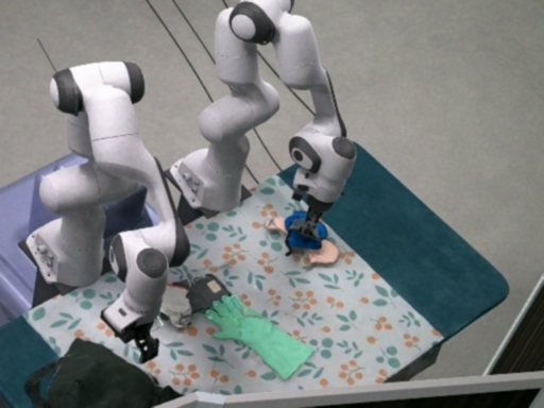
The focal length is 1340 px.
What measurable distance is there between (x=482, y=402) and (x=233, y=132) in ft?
4.482

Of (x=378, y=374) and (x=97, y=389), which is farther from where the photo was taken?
(x=378, y=374)

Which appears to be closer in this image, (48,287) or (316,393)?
(316,393)

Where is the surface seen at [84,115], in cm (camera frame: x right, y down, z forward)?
(-44.1, -20.9, 314.9)

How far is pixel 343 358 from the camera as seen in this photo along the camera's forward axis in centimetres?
355.5

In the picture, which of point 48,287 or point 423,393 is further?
point 48,287

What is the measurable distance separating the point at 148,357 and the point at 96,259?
1.590ft

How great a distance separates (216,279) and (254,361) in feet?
0.874

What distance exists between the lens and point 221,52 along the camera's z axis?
345.2 cm

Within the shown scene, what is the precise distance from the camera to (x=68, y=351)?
10.979 ft

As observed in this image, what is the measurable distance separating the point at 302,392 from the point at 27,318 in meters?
1.386

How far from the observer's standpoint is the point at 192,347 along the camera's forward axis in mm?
3472

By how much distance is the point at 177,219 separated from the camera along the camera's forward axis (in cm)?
302.6

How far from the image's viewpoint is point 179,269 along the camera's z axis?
3631 millimetres

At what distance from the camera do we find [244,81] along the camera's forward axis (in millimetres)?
3488

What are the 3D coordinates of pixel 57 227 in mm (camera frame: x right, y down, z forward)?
(-560, 62, 3503)

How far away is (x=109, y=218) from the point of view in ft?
12.314
